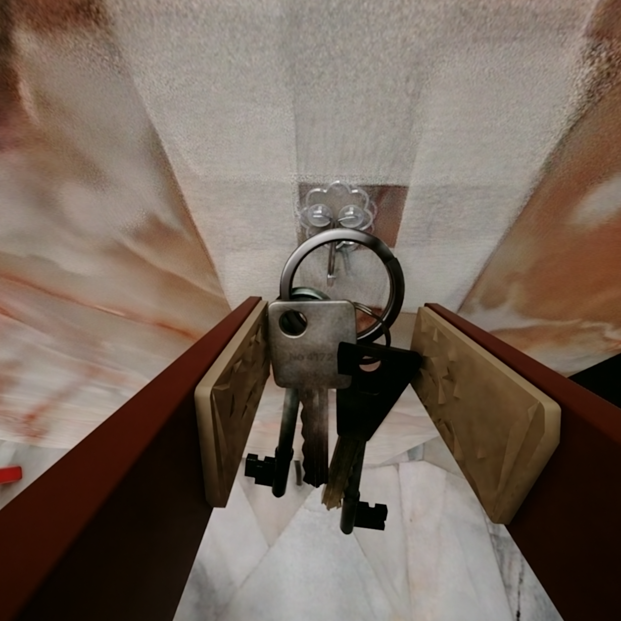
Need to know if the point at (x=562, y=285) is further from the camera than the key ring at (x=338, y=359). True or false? True.
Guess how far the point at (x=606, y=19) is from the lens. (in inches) 1.8in.
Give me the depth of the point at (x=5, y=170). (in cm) 7.0cm.
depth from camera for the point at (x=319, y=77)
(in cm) 5.2cm.
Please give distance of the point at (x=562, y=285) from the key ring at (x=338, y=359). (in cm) 10.5cm.
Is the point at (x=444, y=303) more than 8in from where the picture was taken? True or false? False.
